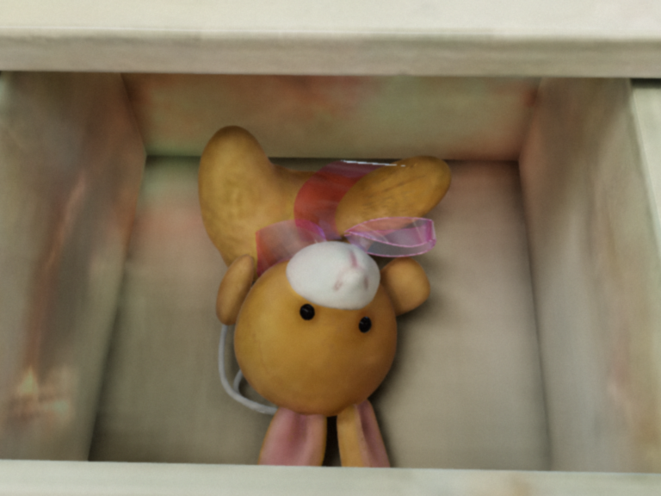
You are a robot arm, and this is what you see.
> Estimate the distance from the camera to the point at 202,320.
From the lens, the point at 202,320 is about 204 mm away.
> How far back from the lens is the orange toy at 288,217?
The scene depth at the orange toy at 288,217 is 186 mm.
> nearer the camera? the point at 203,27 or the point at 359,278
The point at 203,27 and the point at 359,278 differ in depth, and the closer of them is the point at 203,27.
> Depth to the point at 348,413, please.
Measured from the camera, the point at 348,413 is 178 mm away.
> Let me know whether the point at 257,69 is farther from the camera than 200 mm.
no
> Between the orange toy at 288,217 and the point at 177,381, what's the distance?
Straight-line distance, the orange toy at 288,217 to the point at 177,381: 47 mm.
